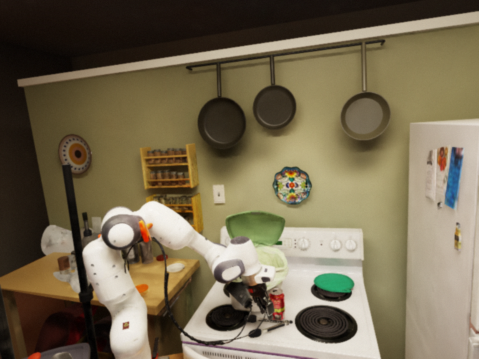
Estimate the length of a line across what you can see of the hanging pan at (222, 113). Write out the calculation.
Actual size ≈ 21.9 cm
Edges: (207, 101), (244, 114)
Size in the image = √((244 - 207)² + (114 - 101)²) = 39 px
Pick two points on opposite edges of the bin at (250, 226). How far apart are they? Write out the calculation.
Actual size ≈ 27.1 cm
Edges: (226, 228), (283, 228)
Size in the image = 283 - 226 = 57 px
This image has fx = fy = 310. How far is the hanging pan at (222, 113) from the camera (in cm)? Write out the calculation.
Depth = focal length × actual size / size in the image = 310 × 21.9 / 39 = 174.1 cm
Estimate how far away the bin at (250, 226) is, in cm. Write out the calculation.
Depth = focal length × actual size / size in the image = 310 × 27.1 / 57 = 147.4 cm
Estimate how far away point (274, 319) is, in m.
1.291
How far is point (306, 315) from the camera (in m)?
1.315
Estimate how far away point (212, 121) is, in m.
1.744
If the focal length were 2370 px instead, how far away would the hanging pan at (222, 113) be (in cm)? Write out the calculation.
Depth = focal length × actual size / size in the image = 2370 × 21.9 / 39 = 1330.8 cm
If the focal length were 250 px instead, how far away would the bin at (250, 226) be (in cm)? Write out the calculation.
Depth = focal length × actual size / size in the image = 250 × 27.1 / 57 = 118.9 cm
